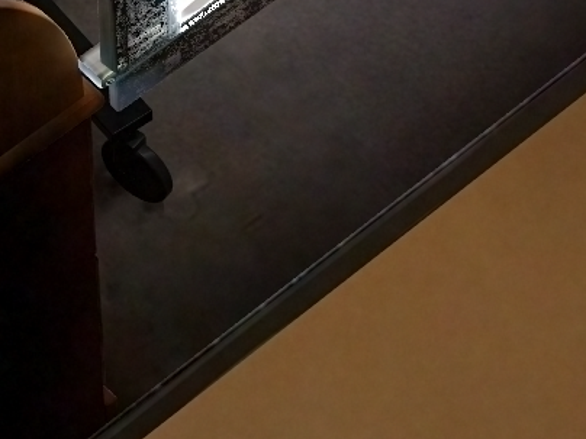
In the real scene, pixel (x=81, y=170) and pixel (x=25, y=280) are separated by seventeen centimetres, point to point.
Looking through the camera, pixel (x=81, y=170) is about four hundred forty-six centimetres away.
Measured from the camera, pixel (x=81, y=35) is five hundred eleven centimetres away.
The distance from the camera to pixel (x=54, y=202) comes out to four hundred forty-six centimetres.
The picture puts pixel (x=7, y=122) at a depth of four hundred twenty-eight centimetres.
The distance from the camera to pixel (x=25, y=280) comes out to four hundred fifty-three centimetres.
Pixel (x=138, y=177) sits five hundred twelve centimetres from the camera.
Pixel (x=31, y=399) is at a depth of four hundred seventy-five centimetres.
